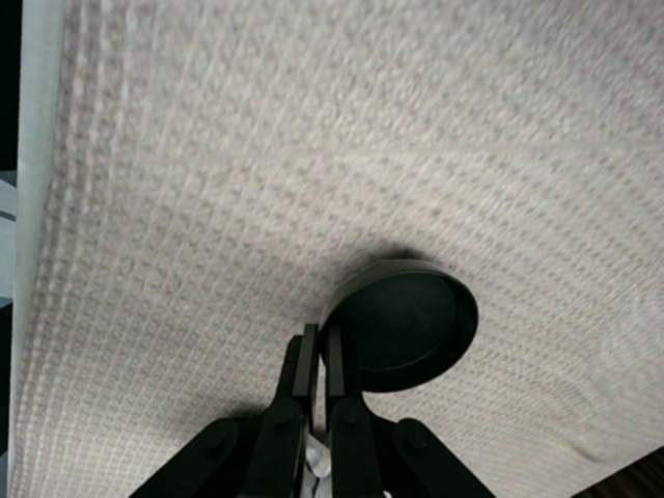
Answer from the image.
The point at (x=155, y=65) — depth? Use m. 0.083 metres
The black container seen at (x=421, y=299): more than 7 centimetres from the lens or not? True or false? true
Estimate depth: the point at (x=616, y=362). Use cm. 18.7 centimetres
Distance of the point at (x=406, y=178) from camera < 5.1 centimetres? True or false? false
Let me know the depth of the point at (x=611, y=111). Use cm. 10.5 centimetres
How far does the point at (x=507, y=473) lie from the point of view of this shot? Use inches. 10.2 inches
